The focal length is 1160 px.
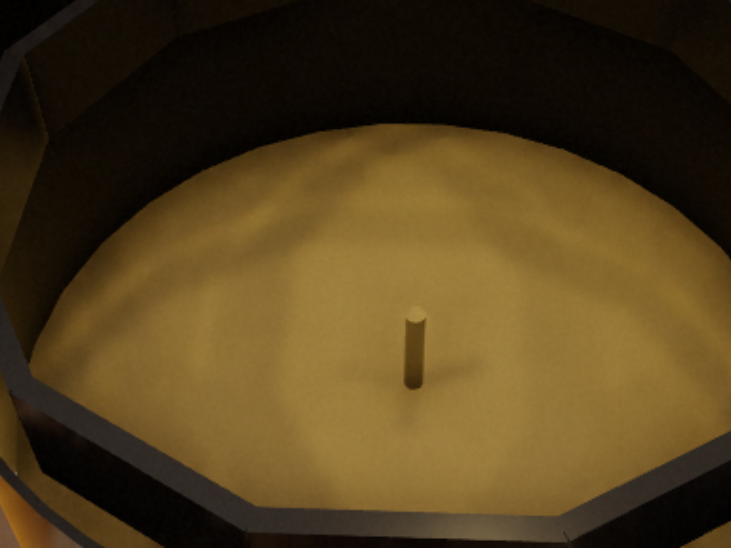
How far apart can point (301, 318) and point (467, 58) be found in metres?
0.03

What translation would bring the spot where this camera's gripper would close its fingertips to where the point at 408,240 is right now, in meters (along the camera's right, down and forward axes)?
(-0.001, -0.004, 0.010)

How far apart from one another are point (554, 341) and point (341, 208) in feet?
0.08

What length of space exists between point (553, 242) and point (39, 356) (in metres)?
0.04

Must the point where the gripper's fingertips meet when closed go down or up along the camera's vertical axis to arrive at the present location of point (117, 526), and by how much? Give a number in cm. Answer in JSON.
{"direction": "down", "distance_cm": 1.8}

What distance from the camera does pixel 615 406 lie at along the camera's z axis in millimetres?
92

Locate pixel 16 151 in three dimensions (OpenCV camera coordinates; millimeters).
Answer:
(-24, -8, 79)

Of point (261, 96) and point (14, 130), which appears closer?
point (14, 130)

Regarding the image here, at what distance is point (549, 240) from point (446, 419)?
0.02 meters

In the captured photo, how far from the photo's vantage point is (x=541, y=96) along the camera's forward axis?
10.8cm

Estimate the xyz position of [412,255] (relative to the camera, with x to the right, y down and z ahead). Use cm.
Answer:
(0.4, -0.2, 10.3)

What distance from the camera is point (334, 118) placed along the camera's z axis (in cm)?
11.3

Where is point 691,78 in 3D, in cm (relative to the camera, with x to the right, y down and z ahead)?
(2.7, -1.6, 9.6)

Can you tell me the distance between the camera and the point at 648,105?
102mm

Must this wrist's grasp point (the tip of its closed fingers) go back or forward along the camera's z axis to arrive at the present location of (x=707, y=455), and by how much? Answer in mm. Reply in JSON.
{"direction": "back", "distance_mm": 37}

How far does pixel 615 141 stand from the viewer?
0.11m

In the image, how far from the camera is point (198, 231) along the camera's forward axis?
0.10 metres

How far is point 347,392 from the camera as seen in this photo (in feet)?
0.30

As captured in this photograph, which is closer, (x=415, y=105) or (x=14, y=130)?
(x=14, y=130)

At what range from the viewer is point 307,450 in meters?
0.09

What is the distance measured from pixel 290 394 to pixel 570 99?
0.127ft

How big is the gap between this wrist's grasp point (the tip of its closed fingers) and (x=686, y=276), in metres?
0.02

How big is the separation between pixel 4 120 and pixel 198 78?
0.03 m

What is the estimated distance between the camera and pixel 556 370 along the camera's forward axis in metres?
0.09
